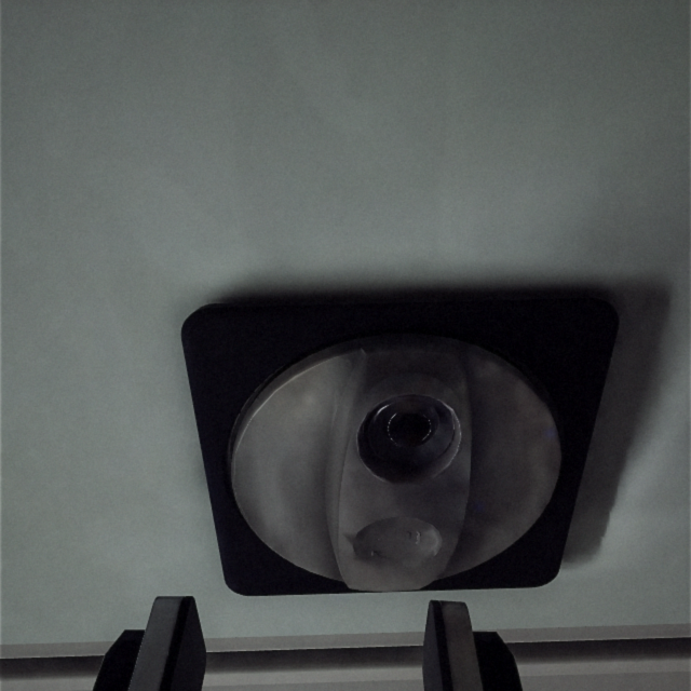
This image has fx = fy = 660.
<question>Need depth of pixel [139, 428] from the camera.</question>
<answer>147 mm</answer>
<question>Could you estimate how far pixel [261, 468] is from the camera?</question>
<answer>146 mm</answer>
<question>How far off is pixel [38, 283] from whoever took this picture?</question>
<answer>127 mm</answer>
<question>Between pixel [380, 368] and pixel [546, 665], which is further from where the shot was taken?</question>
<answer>pixel [546, 665]</answer>
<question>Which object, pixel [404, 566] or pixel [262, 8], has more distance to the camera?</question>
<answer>pixel [404, 566]</answer>
